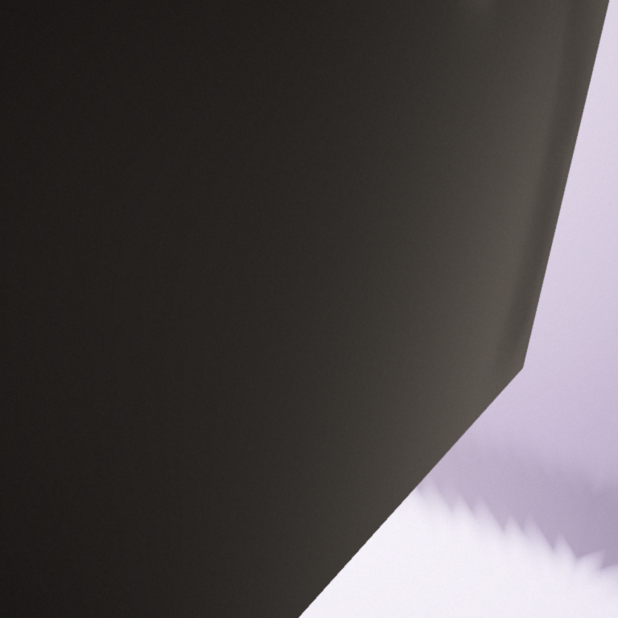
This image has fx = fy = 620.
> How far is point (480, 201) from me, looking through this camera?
1.907 metres.
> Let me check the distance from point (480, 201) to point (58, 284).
1.547 metres.
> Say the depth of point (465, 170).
1.690 metres.
